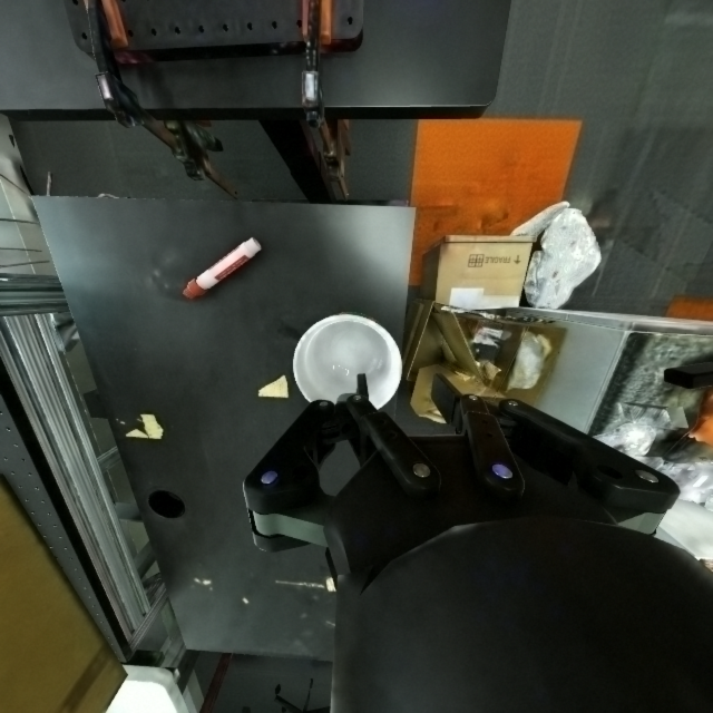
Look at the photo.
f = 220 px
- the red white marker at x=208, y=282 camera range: 28.6cm
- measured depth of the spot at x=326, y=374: 31.4cm
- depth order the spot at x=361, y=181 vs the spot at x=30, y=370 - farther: The spot at x=361, y=181
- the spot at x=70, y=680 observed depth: 37.2cm
